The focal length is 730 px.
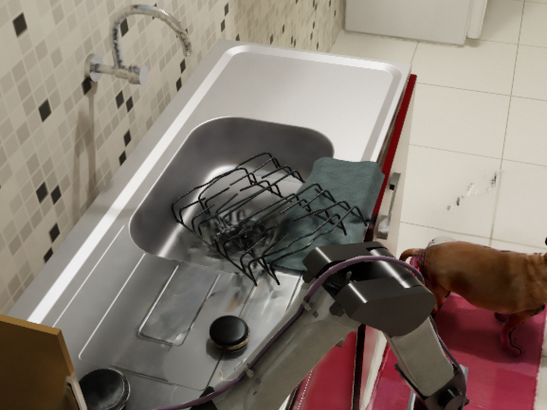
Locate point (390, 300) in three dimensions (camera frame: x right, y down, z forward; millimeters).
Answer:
(118, 97, 738)

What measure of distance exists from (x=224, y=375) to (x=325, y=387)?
0.26 meters

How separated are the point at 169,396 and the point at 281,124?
754mm

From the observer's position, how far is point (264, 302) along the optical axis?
1287 mm

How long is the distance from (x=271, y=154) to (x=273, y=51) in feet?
1.10

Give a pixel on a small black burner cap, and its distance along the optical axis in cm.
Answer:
(232, 334), 120.2 cm

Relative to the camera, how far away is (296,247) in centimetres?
138.1

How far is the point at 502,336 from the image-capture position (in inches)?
85.68

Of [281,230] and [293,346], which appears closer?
[293,346]

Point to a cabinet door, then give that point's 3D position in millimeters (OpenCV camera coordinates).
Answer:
(384, 208), at (243, 8, 1599)

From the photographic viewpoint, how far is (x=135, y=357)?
1208 mm

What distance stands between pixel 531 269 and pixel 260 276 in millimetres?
989

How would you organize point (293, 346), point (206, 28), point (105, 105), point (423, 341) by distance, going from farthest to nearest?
1. point (206, 28)
2. point (105, 105)
3. point (423, 341)
4. point (293, 346)

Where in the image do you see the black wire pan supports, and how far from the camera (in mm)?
(244, 271), 1309 mm

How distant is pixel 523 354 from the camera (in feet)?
7.15

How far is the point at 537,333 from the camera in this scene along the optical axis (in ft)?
7.33

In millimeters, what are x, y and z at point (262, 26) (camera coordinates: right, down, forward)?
(-38, -597, 2450)

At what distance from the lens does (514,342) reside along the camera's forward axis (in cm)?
221.4

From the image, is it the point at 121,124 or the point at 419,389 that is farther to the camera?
the point at 121,124

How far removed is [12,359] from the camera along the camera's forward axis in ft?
3.04

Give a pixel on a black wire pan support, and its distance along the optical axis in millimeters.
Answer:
(360, 217), 1339 millimeters
